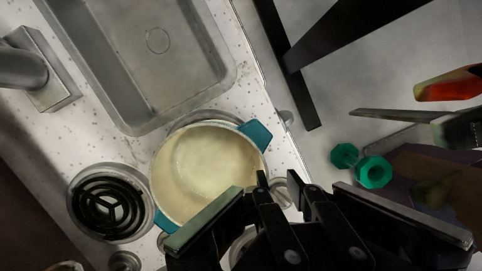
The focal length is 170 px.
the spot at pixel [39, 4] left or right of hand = Left
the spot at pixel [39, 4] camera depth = 210 mm
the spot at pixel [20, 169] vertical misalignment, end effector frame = 26 mm down
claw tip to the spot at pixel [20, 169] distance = 369 mm
